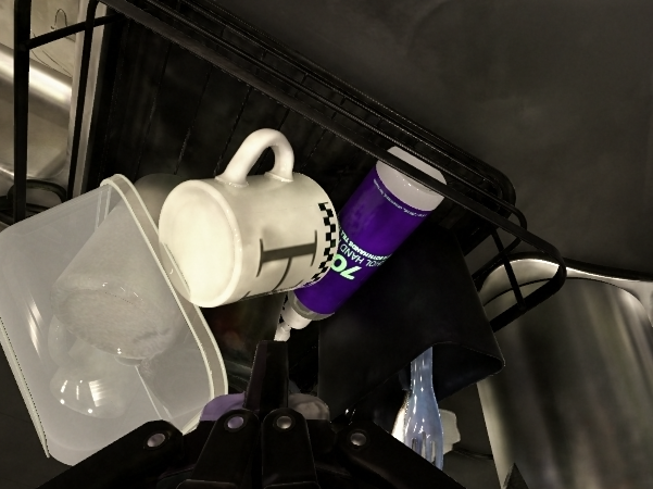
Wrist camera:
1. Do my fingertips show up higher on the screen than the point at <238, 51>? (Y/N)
N
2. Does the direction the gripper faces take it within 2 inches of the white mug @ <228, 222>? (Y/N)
Y
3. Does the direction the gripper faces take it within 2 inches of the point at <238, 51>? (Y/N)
N
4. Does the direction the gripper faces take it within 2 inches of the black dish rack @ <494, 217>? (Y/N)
N
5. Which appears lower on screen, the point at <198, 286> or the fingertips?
The fingertips
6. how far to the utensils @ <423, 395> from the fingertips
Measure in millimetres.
Around 183 millimetres
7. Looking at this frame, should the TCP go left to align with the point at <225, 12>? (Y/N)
Y
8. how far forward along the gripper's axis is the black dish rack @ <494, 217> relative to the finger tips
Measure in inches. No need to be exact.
Around 3 inches
